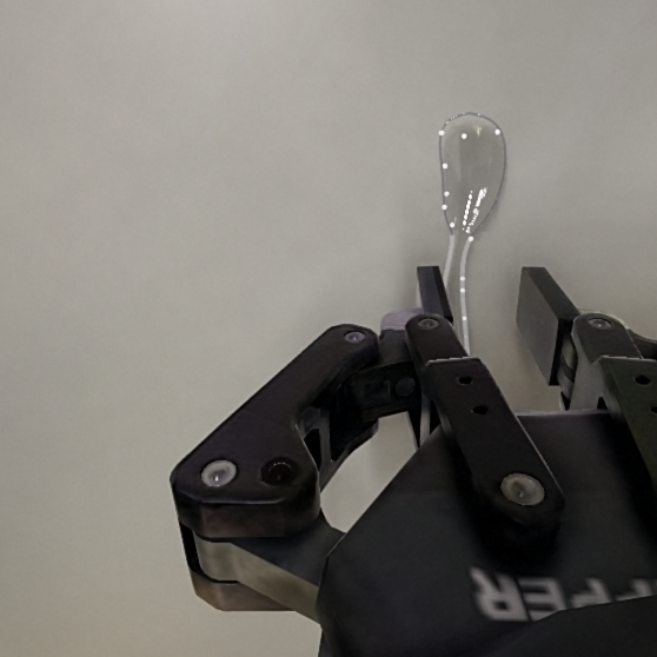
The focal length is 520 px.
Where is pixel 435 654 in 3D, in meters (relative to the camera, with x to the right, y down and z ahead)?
(0.013, 0.038, 0.063)

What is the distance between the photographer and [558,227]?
179 millimetres

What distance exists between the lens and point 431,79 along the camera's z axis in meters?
0.159

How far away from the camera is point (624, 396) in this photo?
3.61 inches

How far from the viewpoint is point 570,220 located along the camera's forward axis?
177 millimetres

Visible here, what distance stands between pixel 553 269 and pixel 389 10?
10.7 centimetres

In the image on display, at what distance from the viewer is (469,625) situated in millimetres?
66

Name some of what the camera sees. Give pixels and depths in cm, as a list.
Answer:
- clear plastic spoon (464, 200): 17.5 cm

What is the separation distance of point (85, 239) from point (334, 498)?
15.4 centimetres

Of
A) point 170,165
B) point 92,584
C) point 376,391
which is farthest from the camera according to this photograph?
point 92,584

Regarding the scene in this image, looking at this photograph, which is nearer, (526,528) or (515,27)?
(526,528)

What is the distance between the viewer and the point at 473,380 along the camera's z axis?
0.322ft

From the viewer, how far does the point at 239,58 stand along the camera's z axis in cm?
16.0

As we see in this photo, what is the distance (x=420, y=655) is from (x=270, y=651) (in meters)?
0.279

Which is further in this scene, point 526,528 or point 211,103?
point 211,103

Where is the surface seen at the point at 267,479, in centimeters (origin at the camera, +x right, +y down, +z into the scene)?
(-0.9, 2.4, 8.5)

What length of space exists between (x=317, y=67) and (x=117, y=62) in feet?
0.211

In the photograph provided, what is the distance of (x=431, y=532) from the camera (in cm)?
7.8
